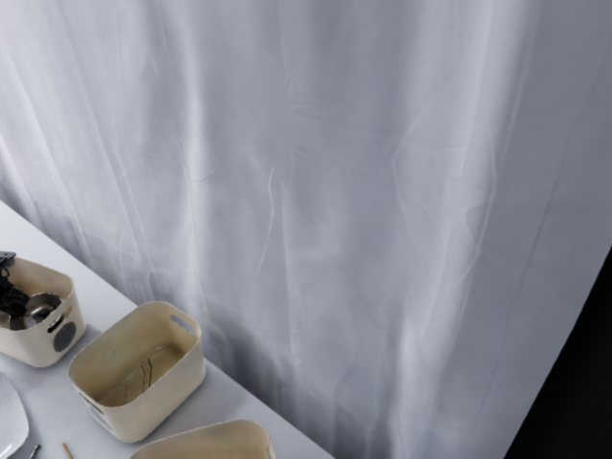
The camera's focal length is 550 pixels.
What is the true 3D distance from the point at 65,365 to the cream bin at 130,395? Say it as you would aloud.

one hundred eighty-five millimetres

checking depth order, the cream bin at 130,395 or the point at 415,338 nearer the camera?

the point at 415,338

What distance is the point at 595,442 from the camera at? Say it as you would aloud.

eight hundred thirty-two millimetres

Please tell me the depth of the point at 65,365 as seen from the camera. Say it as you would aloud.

one thousand two hundred twenty-nine millimetres

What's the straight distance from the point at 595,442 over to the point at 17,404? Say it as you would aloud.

one thousand seventy-nine millimetres

